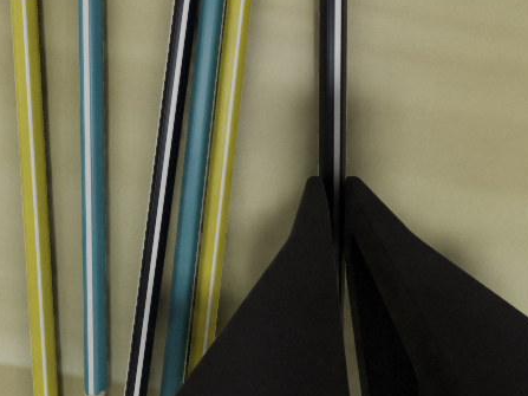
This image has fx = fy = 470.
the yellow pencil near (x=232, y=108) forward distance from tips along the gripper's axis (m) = 0.026
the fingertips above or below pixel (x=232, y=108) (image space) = below
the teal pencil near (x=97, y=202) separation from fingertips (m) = 0.070
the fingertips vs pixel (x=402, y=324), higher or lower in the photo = higher
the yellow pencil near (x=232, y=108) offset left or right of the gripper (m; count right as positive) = -0.028
